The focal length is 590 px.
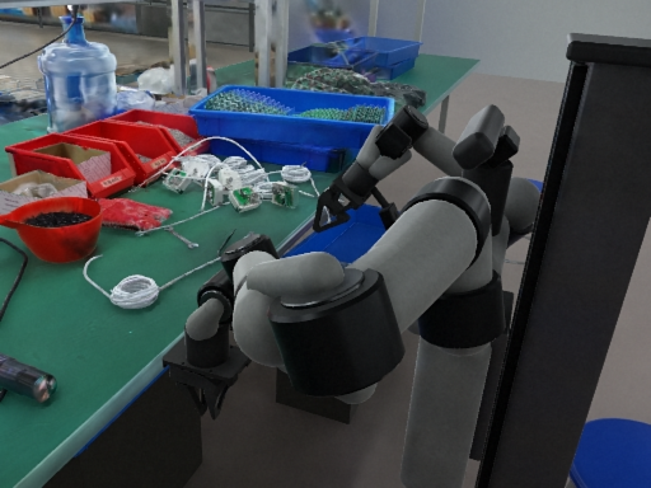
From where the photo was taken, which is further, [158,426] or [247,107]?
[247,107]

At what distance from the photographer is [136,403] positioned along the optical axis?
1285 millimetres

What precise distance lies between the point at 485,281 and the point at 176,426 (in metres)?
1.094

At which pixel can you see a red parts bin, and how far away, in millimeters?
(163,151), 1607 millimeters

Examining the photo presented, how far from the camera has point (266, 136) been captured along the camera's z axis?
5.470ft

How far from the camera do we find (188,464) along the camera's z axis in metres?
1.585

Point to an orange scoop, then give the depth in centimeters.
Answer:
(64, 252), 109.4 centimeters

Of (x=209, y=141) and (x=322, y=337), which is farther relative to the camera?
(x=209, y=141)

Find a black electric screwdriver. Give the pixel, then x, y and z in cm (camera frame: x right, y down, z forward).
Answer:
(33,378), at (-37.8, 17.4, 76.6)

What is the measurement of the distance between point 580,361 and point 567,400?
64 mm

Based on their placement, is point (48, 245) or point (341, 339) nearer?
point (341, 339)

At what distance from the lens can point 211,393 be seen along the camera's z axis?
754 millimetres

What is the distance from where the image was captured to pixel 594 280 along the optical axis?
27.44 inches

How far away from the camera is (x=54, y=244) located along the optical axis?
3.534ft

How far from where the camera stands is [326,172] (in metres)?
1.689

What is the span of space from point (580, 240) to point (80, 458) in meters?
0.984

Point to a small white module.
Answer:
[243,196]

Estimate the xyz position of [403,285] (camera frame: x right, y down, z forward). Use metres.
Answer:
(0.058, 0.031, 0.441)

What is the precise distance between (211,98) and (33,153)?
60.5cm

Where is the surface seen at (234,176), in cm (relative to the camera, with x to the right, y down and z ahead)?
(-23.0, -17.2, 149.7)

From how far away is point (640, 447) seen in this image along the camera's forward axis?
1.187m
